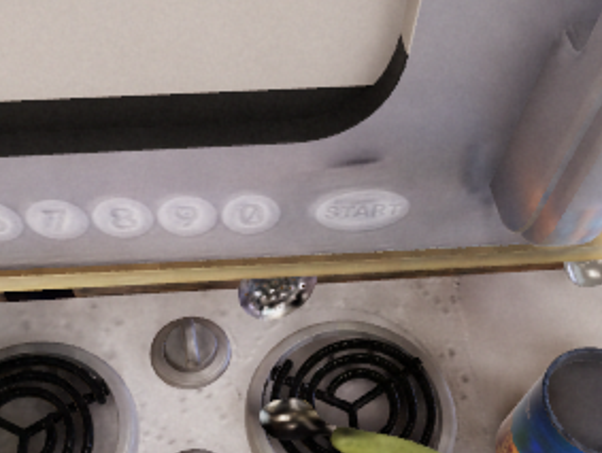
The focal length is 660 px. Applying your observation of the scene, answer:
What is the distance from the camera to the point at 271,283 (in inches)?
15.48

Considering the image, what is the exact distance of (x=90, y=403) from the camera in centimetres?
39.7

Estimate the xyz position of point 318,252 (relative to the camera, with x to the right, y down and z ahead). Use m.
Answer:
(0.005, 0.008, 0.189)

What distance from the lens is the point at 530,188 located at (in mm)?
151

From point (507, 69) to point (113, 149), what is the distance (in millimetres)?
86

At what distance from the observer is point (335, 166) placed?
0.164m

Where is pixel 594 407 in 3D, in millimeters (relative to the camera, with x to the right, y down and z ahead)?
(155, 97, 349)

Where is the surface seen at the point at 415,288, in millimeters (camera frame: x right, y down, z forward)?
(82, 47, 478)

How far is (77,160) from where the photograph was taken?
152mm

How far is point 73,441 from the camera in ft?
1.219

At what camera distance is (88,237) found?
17.3 centimetres

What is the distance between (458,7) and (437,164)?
42 millimetres

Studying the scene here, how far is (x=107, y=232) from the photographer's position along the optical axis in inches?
6.78

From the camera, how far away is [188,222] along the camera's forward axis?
173mm
